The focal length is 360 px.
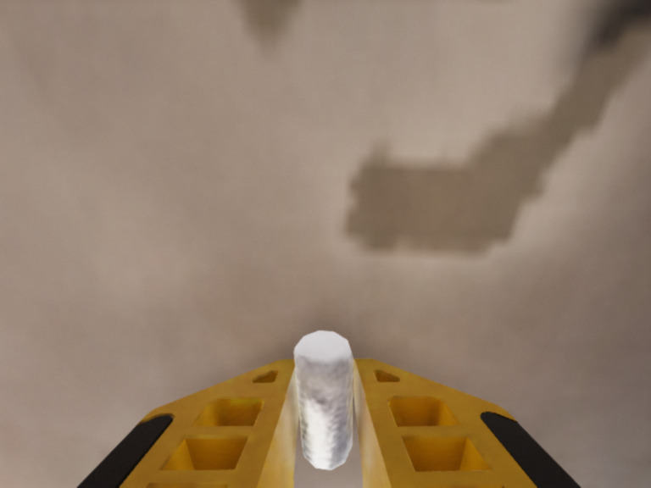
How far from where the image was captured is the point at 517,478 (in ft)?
0.161

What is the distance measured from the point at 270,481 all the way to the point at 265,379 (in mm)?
27

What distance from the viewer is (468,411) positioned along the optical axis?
66 millimetres

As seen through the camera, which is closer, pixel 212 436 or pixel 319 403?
pixel 212 436

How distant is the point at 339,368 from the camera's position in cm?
7.8

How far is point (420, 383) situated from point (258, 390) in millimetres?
35

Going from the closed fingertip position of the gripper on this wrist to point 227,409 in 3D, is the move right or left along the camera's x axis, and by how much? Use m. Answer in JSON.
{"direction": "left", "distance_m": 0.020}

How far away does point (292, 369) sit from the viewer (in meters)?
0.085

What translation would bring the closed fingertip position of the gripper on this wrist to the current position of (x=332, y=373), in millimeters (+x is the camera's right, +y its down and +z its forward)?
(2, -7, -19)

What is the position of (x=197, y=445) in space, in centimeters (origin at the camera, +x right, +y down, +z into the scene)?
(-2.2, 3.4, 6.1)

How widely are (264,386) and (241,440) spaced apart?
17 millimetres

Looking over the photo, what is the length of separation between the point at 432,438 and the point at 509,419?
0.050 feet

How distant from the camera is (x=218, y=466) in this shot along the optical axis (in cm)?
6.3

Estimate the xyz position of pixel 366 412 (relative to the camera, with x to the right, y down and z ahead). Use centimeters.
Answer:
(0.8, 3.3, 7.0)

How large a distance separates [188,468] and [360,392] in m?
0.037

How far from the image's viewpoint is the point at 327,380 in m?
0.077

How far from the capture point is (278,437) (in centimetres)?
6.5

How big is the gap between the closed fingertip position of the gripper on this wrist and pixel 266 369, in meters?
0.018

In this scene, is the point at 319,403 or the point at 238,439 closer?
the point at 238,439

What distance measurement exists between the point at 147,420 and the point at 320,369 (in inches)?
1.34

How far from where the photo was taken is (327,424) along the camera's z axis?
0.274 feet

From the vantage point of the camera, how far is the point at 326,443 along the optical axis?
8.7cm

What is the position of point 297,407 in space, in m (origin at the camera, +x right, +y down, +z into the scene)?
(-0.007, 0.042, 0.092)
